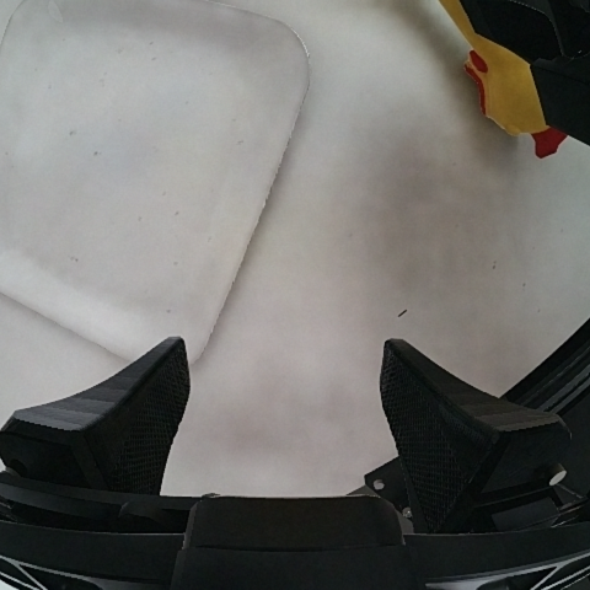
<question>Find how much pixel [239, 143] is above or below the end effector axis, per the wrist camera. Answer in m.</question>
<answer>0.077 m up</answer>
<question>Tell me whether the jaws would still fall short of pixel [439, 284] once pushed 0.048 m along their axis. Answer yes or no.</question>
<answer>yes</answer>
<question>How far forward, along the gripper's axis, is pixel [239, 143] from the tips of the jaws in m?</question>
<answer>approx. 0.104 m</answer>
<question>to point at pixel [478, 379] how must the gripper move in left right and up down
Answer in m.</question>
<answer>0.150 m right, then 0.085 m down</answer>
<question>how much further does the gripper need to advance to be level with pixel [478, 379]
Answer in m.</question>
<answer>approx. 0.093 m</answer>
